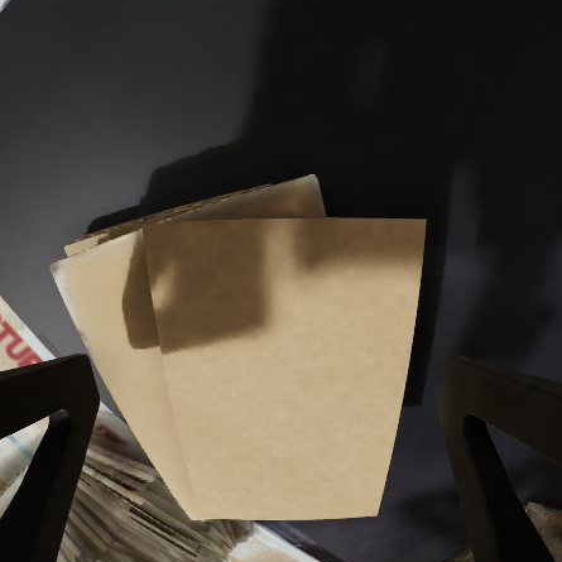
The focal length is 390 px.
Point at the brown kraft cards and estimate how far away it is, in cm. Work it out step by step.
Position in the image: (301, 371)
Edge pixels: (165, 371), (407, 367)
Apparent size = sqrt((407 - 165)**2 + (371 - 367)**2) = 242 px
True size ~ 6.3 cm
Distance from the camera = focal length * true size / apparent size = 390 * 6.3 / 242 = 10.2 cm
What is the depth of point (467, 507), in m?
0.066
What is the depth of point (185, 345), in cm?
9.5
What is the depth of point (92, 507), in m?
0.133
